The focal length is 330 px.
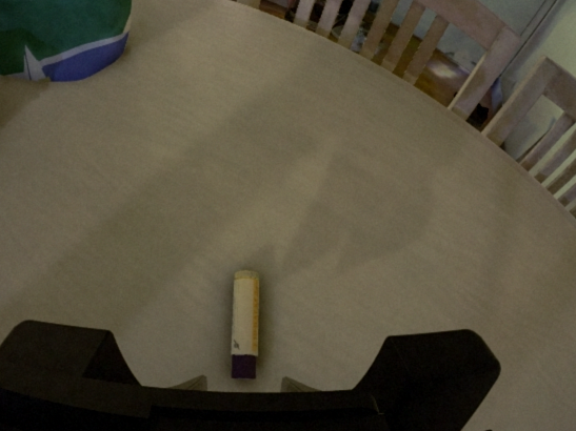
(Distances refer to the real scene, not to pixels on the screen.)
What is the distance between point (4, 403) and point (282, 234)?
0.707ft

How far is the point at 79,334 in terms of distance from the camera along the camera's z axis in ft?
0.139

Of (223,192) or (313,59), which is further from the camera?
(313,59)

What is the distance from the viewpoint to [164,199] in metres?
0.233

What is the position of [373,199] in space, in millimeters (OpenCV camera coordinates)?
(72, -14, 277)

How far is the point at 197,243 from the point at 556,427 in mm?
393

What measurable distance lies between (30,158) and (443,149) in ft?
1.329

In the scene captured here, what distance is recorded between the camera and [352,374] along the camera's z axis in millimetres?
204

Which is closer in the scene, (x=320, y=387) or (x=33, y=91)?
(x=320, y=387)

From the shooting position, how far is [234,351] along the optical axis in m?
0.183

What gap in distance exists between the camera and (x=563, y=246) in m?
0.328

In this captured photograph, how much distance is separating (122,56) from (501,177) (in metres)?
0.450

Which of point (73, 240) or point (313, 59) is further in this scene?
point (313, 59)

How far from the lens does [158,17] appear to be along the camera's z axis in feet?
1.139

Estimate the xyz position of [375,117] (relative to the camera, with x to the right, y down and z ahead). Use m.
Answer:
(0.092, -0.102, 0.330)

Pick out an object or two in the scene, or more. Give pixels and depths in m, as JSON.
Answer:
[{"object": "small cream tube", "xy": [250, 311], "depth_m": 0.194}]

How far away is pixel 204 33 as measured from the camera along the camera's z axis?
0.343m

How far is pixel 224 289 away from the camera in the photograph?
213 mm
